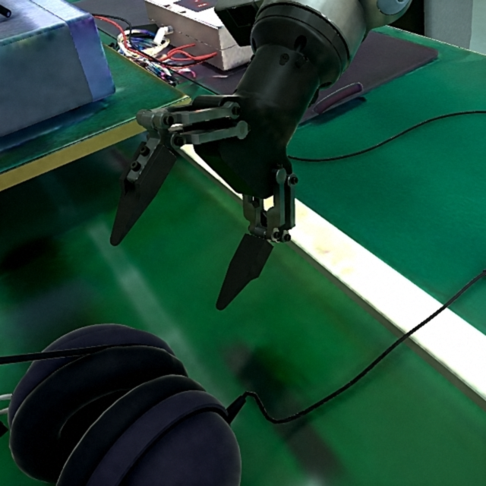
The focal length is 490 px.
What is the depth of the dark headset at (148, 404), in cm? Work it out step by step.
Physical size ≈ 12.8 cm
Edge pixels: (9, 404), (244, 404)
Apparent size = 244 - 9 = 235 px
Distance = focal length · physical size / apparent size = 490 · 12.8 / 235 = 26.7 cm
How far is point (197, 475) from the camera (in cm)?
22.5
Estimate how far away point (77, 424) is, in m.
0.28
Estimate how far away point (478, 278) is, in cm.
37.7
